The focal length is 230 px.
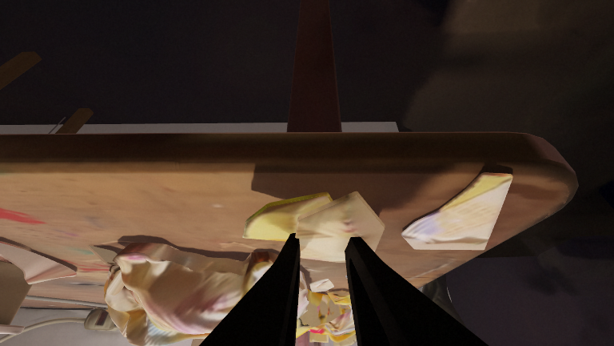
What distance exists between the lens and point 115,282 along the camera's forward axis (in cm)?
19.1

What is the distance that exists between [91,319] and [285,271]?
0.800 m

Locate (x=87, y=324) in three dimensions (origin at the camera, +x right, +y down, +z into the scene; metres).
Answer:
(-0.543, 0.375, 0.567)

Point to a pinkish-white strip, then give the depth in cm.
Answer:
(38, 265), 20.8 cm

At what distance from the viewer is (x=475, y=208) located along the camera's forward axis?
0.119m

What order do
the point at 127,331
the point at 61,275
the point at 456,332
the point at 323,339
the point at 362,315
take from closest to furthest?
the point at 456,332, the point at 362,315, the point at 127,331, the point at 61,275, the point at 323,339

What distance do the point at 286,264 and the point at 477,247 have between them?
14.9 centimetres

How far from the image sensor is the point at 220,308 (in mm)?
183

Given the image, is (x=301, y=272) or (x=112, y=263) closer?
(x=112, y=263)

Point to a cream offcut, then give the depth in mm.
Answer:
(336,217), 86 mm

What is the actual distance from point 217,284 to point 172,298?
0.033 m

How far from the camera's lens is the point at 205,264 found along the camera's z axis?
0.647 feet

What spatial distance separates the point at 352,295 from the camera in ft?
0.341

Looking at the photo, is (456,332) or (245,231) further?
(245,231)

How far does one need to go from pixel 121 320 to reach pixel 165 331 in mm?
49

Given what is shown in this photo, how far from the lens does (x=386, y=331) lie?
6.4 centimetres

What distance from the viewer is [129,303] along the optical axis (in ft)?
0.642

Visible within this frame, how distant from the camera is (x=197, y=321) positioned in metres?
0.178

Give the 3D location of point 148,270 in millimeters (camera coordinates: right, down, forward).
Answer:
(-123, 75, 178)
